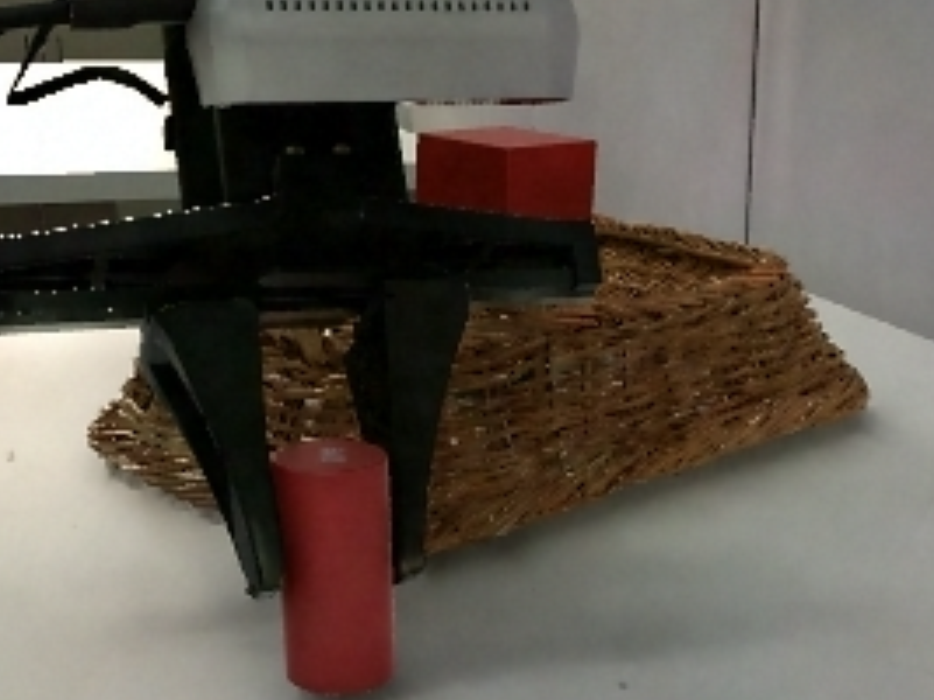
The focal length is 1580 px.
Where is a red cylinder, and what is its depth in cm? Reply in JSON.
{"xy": [327, 540], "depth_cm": 38.8}
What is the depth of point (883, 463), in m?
0.61
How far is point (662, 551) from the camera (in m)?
0.52
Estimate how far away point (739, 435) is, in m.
0.60
